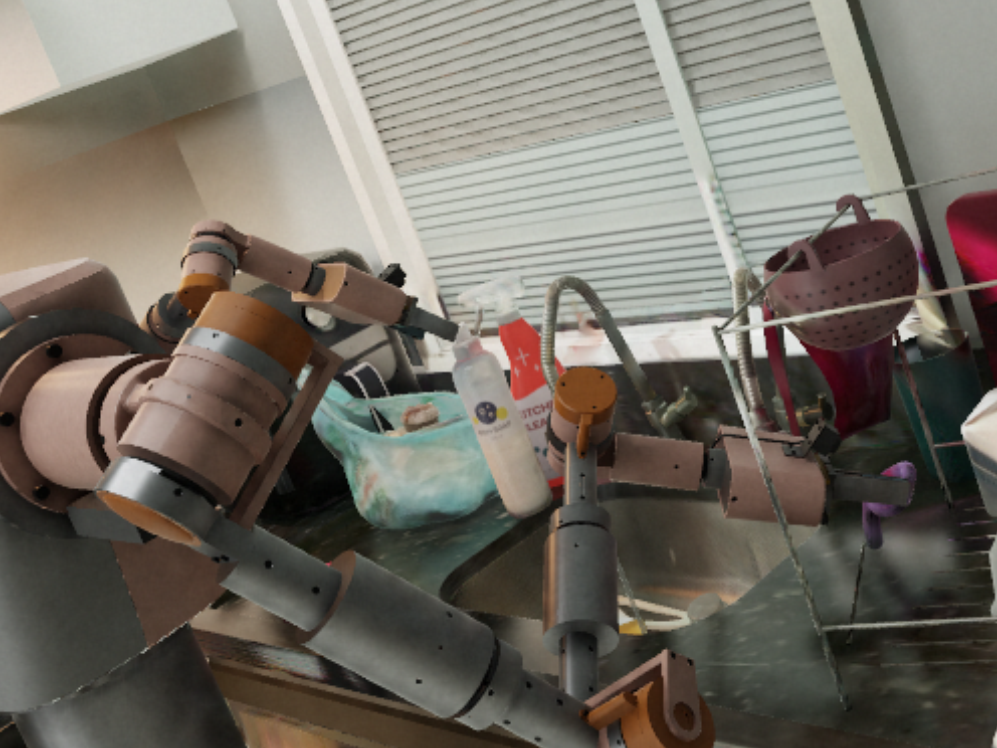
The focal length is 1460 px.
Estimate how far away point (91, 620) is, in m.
1.11
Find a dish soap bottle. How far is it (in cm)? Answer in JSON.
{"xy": [491, 401], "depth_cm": 181.1}
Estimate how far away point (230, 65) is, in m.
2.33
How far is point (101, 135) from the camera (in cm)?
245.0
